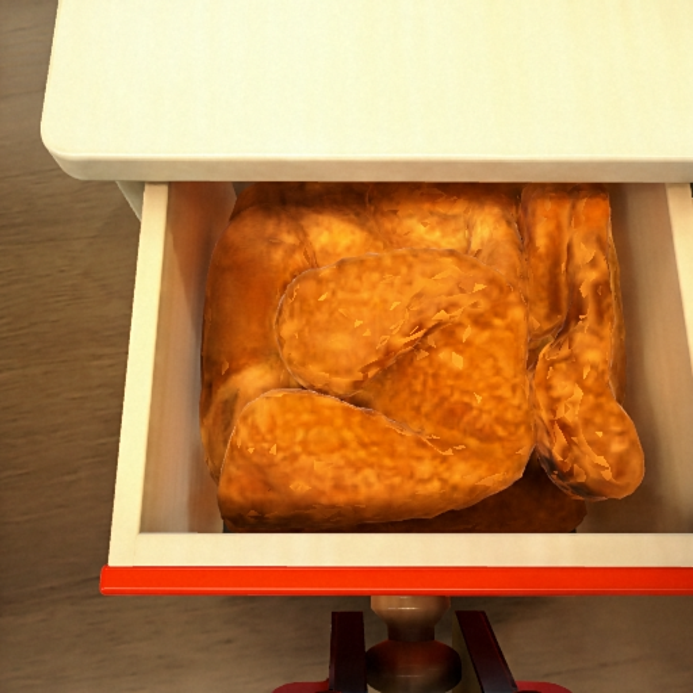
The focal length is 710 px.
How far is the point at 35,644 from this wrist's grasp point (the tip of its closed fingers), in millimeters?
117

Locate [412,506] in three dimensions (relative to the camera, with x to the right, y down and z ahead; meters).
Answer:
(0.014, 0.035, 0.156)

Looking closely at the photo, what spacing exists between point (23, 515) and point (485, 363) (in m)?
0.155

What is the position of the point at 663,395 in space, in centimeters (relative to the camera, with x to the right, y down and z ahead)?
(6.6, 1.0, 14.8)

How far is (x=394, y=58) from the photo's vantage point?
14.1 centimetres

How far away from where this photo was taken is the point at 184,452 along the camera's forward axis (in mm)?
161

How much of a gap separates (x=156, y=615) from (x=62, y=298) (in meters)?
0.110

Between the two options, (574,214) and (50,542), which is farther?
(50,542)

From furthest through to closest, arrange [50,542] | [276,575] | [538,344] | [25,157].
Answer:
1. [25,157]
2. [50,542]
3. [538,344]
4. [276,575]

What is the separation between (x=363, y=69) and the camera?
0.141 metres

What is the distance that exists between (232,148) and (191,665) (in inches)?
6.05

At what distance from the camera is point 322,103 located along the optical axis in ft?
0.454

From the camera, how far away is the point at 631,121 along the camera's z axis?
0.450 ft

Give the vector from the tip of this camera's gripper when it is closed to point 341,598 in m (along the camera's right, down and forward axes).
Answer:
(-0.016, 0.004, 0.047)

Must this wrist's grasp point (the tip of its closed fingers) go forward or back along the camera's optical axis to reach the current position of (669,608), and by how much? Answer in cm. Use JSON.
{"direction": "forward", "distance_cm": 4.6}

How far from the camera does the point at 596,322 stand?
15.4cm

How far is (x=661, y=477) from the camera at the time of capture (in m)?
0.149

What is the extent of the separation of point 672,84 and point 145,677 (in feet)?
0.673

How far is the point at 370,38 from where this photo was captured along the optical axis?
143 mm

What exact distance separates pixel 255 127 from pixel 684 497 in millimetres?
109

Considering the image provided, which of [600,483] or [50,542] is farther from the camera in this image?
[50,542]

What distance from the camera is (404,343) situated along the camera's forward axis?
161 millimetres

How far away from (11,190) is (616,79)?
0.210 meters

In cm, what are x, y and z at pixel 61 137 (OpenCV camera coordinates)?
(-5.4, -4.0, 13.7)

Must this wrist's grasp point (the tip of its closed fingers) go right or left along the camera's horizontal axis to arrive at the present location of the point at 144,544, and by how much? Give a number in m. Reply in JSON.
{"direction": "left", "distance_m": 0.050}

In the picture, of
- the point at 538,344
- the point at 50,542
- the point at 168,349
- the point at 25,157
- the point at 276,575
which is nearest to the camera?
the point at 276,575
